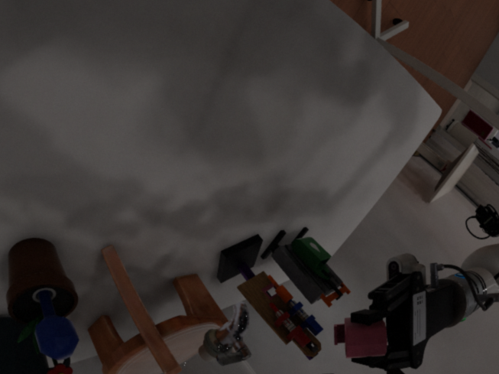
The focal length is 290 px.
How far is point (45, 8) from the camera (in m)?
0.10
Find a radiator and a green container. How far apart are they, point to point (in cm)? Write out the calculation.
Radiator: pixel (296, 274), depth ≈ 49.6 cm
Green container: pixel (315, 254), depth ≈ 50.8 cm
Gap in the image plane ≈ 4.8 cm
Depth gap = 50.8 - 49.6 = 1.2 cm
Total distance = sqrt(gap in the image plane^2 + depth gap^2) = sqrt(4.8^2 + 1.2^2) = 4.9 cm
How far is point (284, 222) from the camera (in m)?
0.51
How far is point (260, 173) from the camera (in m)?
0.36
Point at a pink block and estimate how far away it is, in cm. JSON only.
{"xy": [374, 340], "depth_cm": 18.3}
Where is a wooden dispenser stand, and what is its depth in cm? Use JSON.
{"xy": [207, 308], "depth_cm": 38.3}
